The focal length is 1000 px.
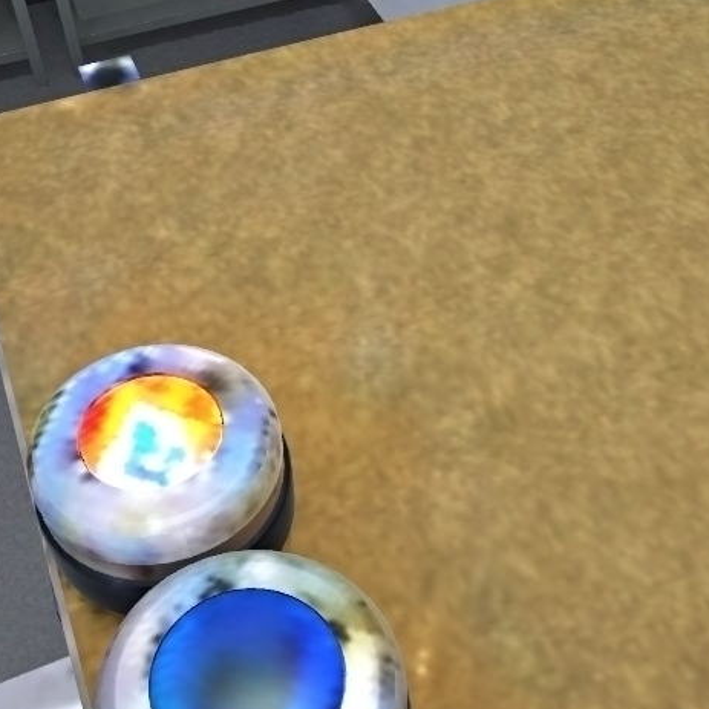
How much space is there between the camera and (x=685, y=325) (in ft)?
1.10

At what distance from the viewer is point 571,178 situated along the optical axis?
383 mm

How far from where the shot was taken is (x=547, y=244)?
1.182 feet

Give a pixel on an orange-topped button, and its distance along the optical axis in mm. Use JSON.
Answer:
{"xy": [245, 487], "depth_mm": 250}

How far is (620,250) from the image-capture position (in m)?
0.36

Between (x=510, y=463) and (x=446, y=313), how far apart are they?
0.206 ft

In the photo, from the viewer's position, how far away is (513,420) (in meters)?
0.31

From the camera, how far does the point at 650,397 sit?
316mm

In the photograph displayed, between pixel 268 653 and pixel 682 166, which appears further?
pixel 682 166

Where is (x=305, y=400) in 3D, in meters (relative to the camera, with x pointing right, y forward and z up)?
(-0.015, 0.316, -0.014)

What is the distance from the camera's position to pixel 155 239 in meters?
0.36

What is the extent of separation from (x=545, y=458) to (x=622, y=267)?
0.287 feet

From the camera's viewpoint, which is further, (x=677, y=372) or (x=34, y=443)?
(x=677, y=372)

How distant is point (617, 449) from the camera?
303mm

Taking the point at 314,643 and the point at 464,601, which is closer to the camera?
the point at 314,643

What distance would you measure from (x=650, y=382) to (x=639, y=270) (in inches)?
1.95

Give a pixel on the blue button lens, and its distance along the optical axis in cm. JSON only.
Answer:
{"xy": [219, 680], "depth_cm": 21.2}

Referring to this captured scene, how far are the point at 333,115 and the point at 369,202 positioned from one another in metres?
0.06

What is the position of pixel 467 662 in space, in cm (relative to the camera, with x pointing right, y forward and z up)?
(2.9, 25.9, -8.0)
